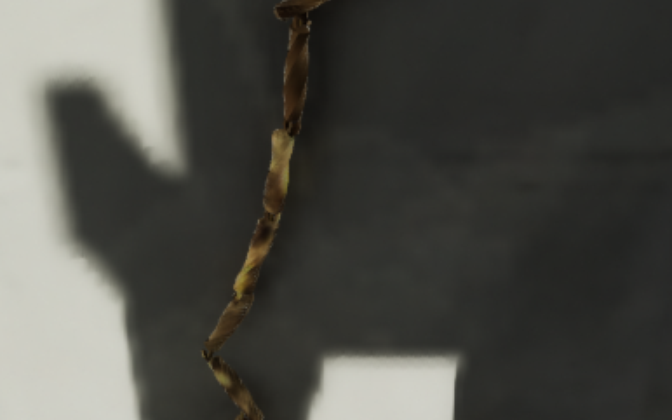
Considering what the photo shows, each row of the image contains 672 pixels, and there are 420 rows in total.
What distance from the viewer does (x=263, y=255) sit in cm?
14.3

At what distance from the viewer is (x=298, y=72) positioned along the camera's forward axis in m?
0.128

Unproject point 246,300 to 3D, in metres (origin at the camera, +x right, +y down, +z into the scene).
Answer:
(-0.011, 0.011, 0.148)

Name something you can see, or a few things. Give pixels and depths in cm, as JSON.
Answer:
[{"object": "gold link chain", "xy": [279, 159], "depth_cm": 13.4}]

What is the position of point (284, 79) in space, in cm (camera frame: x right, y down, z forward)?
(-0.6, -1.4, 12.9)

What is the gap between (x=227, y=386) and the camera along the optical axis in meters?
0.157

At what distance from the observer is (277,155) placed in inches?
5.28

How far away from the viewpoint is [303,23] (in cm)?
12.6

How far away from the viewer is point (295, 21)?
12.5cm

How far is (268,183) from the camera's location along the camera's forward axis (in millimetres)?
137

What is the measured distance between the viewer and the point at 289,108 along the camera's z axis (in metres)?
0.131
